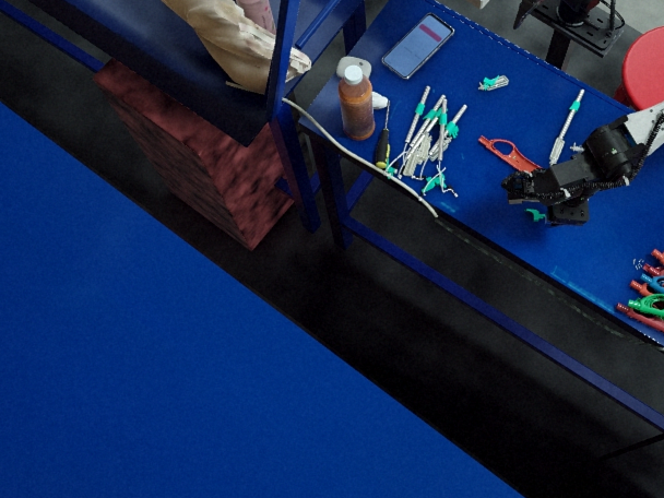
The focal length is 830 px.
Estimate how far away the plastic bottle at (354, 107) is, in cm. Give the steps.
Real size ≈ 6.0 cm
Endpoints: (340, 109), (373, 106)
Size in pixels = sqrt((373 - 340)^2 + (109 - 106)^2) = 33 px
Distance from the camera = focal length * real size / size in pixels = 830 * 6.0 / 33 = 150.9 cm
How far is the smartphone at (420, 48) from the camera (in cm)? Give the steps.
Real size ≈ 7.0 cm
Endpoints: (406, 34), (429, 57)
Size in pixels = sqrt((429 - 406)^2 + (57 - 34)^2) = 33 px
Distance from the camera = focal length * real size / size in pixels = 830 * 7.0 / 33 = 176.1 cm
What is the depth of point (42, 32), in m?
2.33
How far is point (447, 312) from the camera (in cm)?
226.9
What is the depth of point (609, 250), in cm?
155.6
